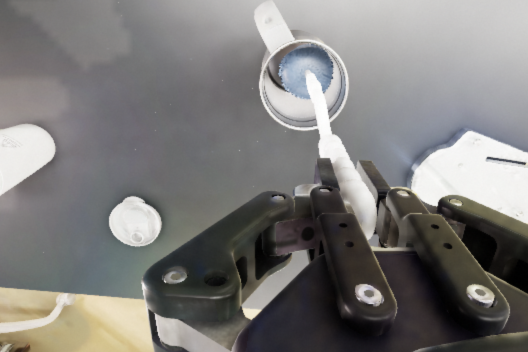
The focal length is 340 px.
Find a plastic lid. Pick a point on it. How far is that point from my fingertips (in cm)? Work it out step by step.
Where the fingertips would meet: at (342, 176), depth: about 17.4 cm
Plastic lid: at (127, 217), depth: about 60.2 cm
Forward = object depth - fingertip depth = 60.2 - 17.4 = 42.8 cm
Right of the fingertips: about -32.9 cm
Down from the fingertips: about 7.8 cm
Straight-line distance = sqrt(forward^2 + right^2 + down^2) = sqrt(42.8^2 + (-32.9)^2 + 7.8^2) = 54.5 cm
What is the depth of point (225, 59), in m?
0.52
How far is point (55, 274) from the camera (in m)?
0.65
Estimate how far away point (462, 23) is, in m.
0.52
